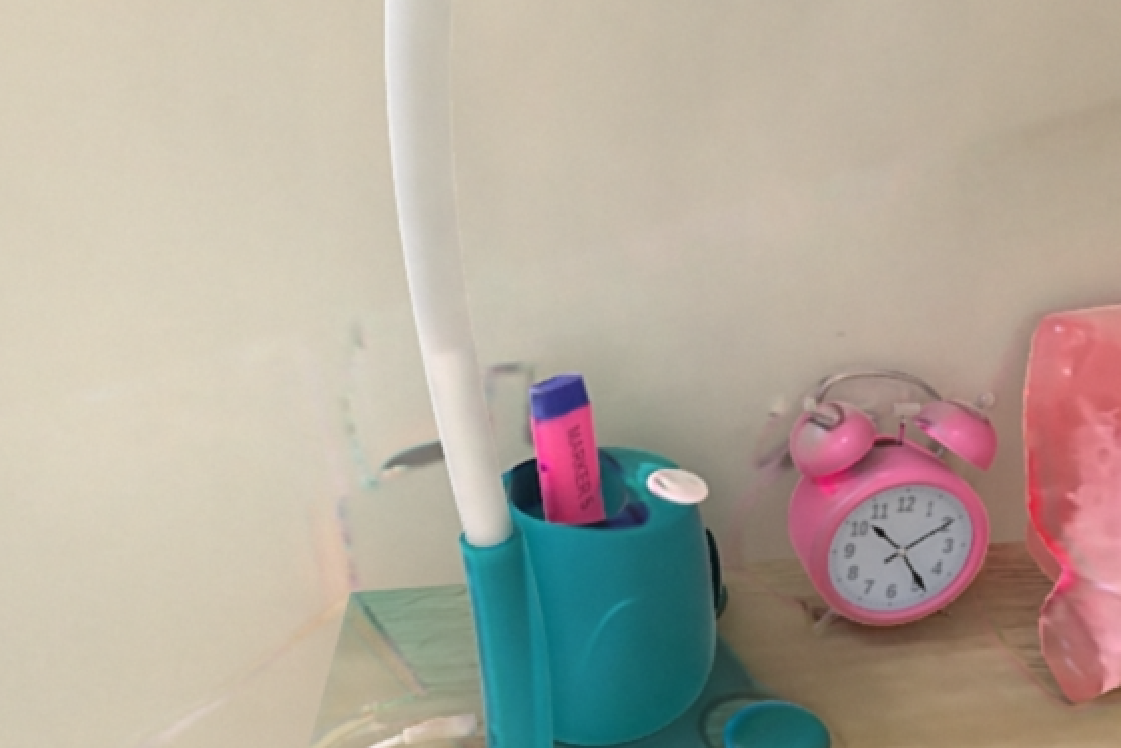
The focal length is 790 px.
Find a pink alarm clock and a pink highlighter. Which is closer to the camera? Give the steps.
Pink alarm clock: at (929, 526), depth ≈ 36.3 cm
Pink highlighter: at (578, 506), depth ≈ 32.1 cm
Compare the depths: 32.1 < 36.3
Answer: pink highlighter
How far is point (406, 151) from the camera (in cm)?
21.1
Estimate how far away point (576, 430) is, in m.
0.312
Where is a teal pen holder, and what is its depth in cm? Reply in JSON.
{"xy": [568, 648], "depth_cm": 30.5}
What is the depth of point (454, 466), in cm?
26.3
